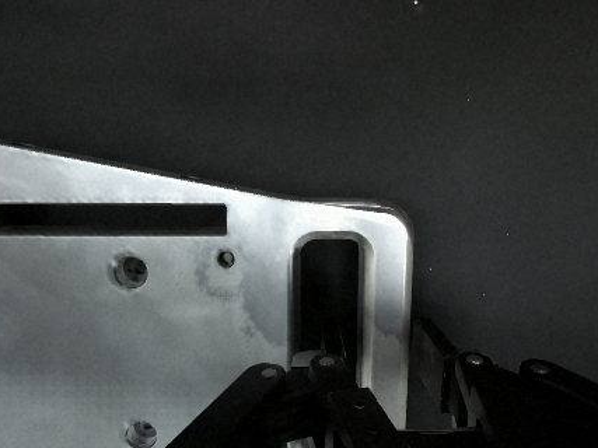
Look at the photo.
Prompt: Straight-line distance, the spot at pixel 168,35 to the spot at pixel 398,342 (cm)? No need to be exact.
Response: 16 cm

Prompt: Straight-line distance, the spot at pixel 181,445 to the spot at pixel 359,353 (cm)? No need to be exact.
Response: 10 cm

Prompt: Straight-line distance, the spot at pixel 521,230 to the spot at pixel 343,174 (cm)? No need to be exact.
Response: 9 cm

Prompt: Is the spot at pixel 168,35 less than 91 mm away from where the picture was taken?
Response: Nope

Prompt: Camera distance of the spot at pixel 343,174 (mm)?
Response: 170 mm

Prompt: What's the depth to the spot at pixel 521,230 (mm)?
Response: 174 mm

